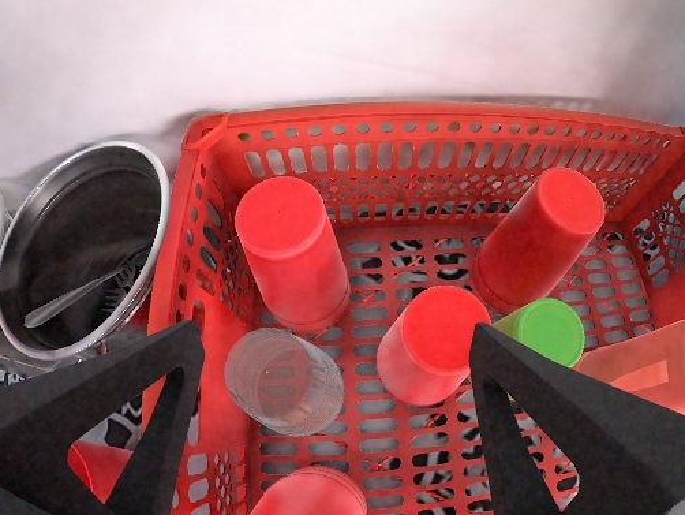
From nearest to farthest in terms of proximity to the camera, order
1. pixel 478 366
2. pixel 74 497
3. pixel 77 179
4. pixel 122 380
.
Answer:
pixel 74 497
pixel 122 380
pixel 478 366
pixel 77 179

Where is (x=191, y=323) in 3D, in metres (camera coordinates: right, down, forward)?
(-0.044, 0.019, 0.102)

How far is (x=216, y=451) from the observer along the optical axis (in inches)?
8.24

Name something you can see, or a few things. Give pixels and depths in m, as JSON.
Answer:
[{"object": "clear cup", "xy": [289, 380], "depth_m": 0.191}, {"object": "red cup", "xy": [429, 342], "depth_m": 0.200}, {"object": "red crate", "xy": [206, 137], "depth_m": 0.224}]

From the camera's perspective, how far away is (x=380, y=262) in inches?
13.59

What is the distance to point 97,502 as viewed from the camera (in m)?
0.05

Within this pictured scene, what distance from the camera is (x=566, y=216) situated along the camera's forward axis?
20.5cm

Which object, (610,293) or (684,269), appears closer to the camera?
(684,269)

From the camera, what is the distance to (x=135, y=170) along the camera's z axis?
9.69 inches

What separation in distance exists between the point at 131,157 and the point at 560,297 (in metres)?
0.39

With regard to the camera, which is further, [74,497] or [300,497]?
[300,497]

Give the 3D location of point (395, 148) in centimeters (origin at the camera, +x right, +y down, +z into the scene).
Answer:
(3.7, -7.7, 25.7)

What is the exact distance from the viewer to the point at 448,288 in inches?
8.35

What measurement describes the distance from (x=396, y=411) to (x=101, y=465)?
227 millimetres

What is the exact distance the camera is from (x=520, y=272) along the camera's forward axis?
255 mm

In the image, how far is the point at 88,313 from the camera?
0.30m

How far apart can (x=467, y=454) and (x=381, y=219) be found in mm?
225

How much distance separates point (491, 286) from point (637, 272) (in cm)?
19.4
